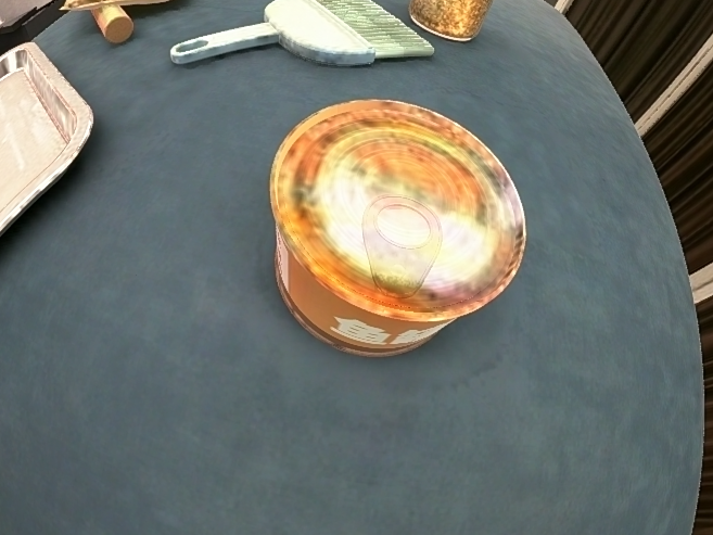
* **measured depth of the hand brush seen at column 357, row 35:** 8 inches
* **measured depth of the spice jar seen at column 463, row 3:** 9 inches
* **measured depth of the long rod seen at column 109, row 21:** 7 inches
* **measured depth of the spot at pixel column 513, row 466:** 5 inches
* **measured depth of the spot at pixel column 442, row 132:** 5 inches
* **measured depth of the spot at pixel column 684, row 459:** 5 inches
* **viewer distance to the spot at pixel column 149, row 88:** 7 inches
